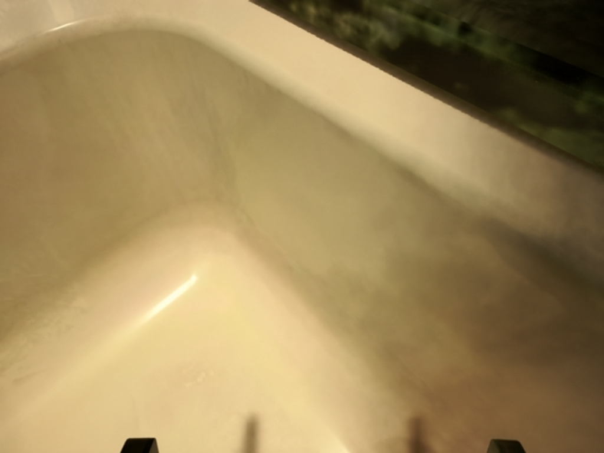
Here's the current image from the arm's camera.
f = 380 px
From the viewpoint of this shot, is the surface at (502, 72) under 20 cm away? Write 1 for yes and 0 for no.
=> 1
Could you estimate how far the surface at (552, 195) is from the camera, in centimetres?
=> Roughly 10.0 cm from the viewpoint.
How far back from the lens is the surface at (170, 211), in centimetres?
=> Its depth is about 28.2 cm.
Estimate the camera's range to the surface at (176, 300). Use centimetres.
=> It's about 29.1 cm away.
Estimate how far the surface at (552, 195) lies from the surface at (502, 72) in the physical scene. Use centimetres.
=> It's about 3.5 cm.
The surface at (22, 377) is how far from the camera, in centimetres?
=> It's 25.8 cm away.
